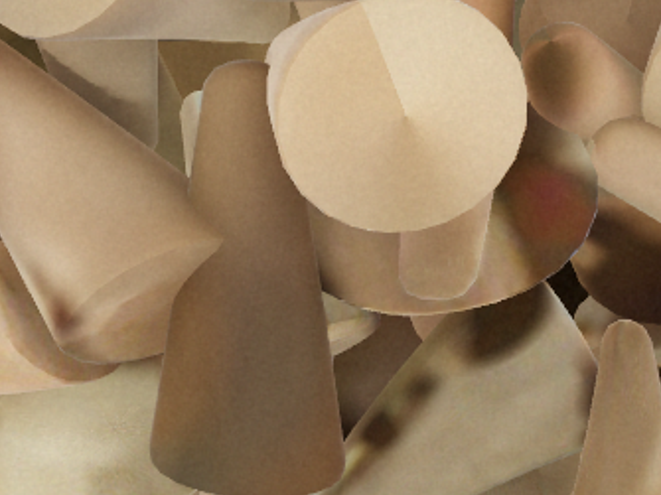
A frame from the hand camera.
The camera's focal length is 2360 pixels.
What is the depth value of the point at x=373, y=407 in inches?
about 8.9 in

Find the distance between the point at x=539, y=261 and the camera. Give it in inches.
about 8.3 in

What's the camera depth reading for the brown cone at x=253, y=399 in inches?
about 8.1 in

